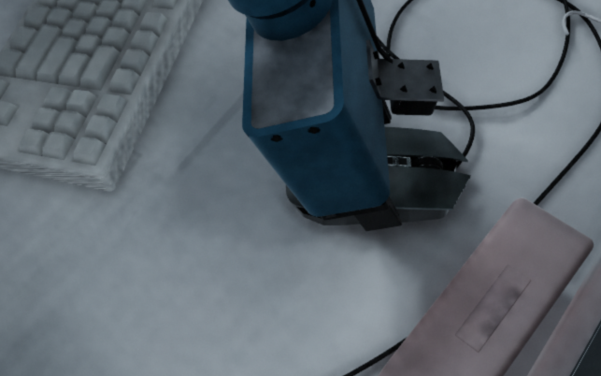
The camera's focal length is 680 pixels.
| the pink digital clock at (450, 334) distance to camera | 335 mm |
| farther target (the white keyboard at (103, 33), the point at (305, 137)) | The white keyboard at (103, 33) |
| the point at (135, 63)-the point at (426, 89) closer to camera | The point at (426, 89) |
| far object the point at (350, 73) vs the point at (34, 154) | The point at (34, 154) |
| the point at (470, 265) z distance from camera | 352 mm |
| Euclidean distance the pink digital clock at (450, 334) to the white keyboard at (103, 33) | 354 mm |
| depth to the point at (36, 164) | 476 mm |
